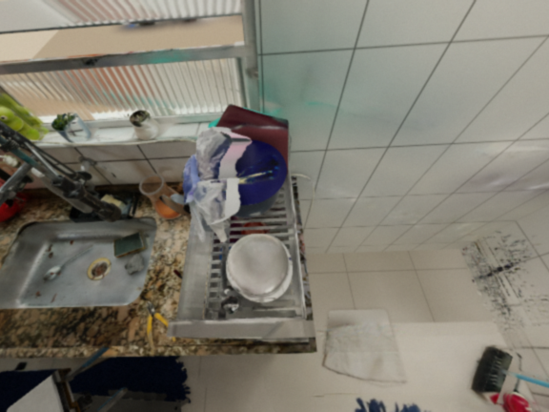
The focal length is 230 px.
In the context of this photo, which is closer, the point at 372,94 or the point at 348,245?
the point at 372,94

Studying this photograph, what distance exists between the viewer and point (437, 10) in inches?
18.20

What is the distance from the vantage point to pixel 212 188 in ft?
1.49

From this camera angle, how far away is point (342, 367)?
131.6 cm

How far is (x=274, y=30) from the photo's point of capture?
46.2cm

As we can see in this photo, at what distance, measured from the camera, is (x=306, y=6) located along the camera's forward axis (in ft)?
1.42

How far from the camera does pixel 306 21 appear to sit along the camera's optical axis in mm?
454

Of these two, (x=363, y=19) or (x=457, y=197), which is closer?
(x=363, y=19)

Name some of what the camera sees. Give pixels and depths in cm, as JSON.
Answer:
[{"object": "black sink faucet", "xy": [83, 195], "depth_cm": 49.3}, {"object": "white floor cloth", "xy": [359, 353], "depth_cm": 135.5}]

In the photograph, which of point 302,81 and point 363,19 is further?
point 302,81

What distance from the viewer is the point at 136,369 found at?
49.88 inches

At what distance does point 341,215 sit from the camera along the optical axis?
3.831ft

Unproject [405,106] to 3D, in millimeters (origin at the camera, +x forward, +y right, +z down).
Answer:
(645, 347, -269)

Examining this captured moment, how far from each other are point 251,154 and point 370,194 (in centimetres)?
67.3

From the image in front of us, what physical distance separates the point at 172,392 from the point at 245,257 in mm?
1298

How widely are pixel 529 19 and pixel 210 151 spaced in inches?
27.19

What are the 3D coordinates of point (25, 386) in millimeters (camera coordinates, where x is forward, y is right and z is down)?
(1201, -1447, 1043)

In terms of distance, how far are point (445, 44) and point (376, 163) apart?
1.242 ft
